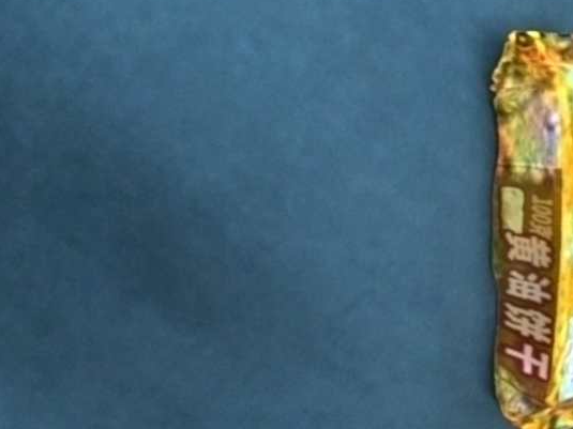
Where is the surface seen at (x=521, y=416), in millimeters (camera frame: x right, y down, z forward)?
(111, 95, 245)

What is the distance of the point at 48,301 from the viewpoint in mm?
220

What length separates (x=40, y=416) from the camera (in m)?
0.223

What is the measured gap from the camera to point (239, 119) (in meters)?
0.231

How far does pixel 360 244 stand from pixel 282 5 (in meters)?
0.106

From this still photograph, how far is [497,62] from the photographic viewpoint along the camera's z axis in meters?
0.257

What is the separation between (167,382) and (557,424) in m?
0.190

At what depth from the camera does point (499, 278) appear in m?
0.258

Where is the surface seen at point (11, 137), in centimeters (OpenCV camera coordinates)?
(-11.0, -3.0, 21.0)

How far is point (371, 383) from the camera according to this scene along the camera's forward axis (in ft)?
0.838

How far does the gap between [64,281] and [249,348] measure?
0.268 ft

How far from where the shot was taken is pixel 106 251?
0.733ft

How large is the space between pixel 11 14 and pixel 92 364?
0.495 feet

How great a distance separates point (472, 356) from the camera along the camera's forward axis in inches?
10.51
